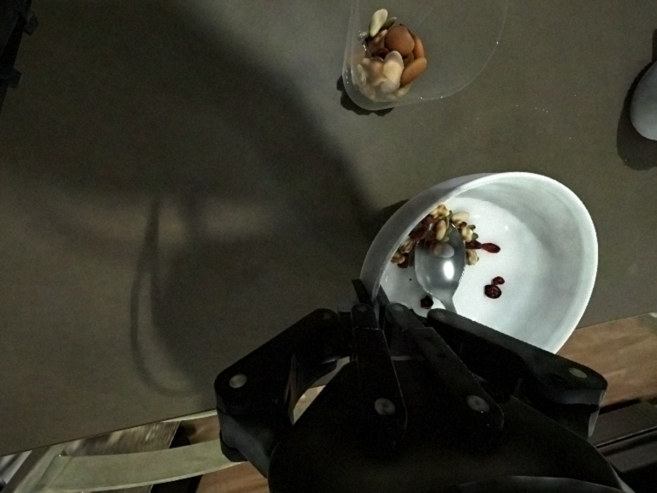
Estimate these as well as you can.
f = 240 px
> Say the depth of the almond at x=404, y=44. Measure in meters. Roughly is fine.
0.16 m
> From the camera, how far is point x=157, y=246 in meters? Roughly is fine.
0.20 m
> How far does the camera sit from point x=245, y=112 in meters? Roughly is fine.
0.18 m
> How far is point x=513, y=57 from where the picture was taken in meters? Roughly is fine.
0.20 m
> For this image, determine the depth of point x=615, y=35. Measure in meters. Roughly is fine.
0.21 m
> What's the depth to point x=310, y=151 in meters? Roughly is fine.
0.20 m
